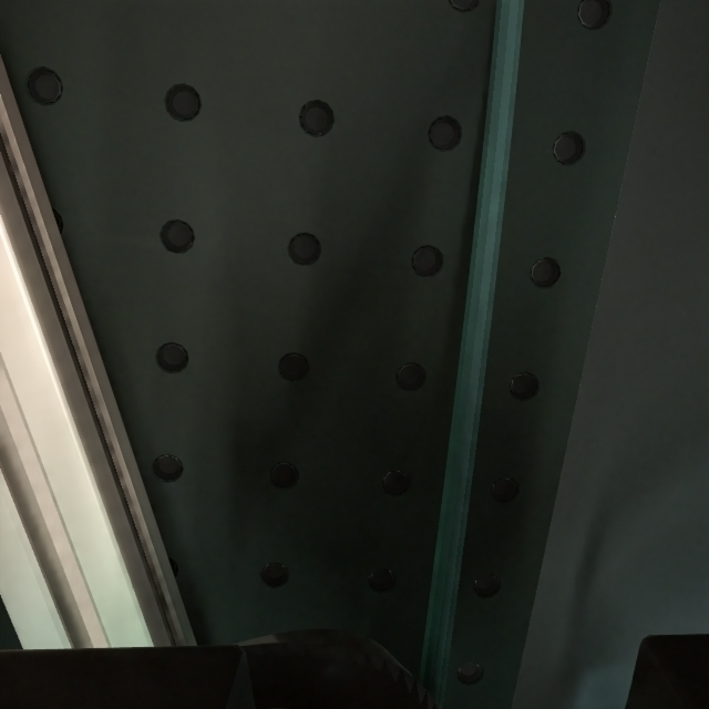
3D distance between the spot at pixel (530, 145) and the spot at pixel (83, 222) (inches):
4
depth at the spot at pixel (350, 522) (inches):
7
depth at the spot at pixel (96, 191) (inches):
6
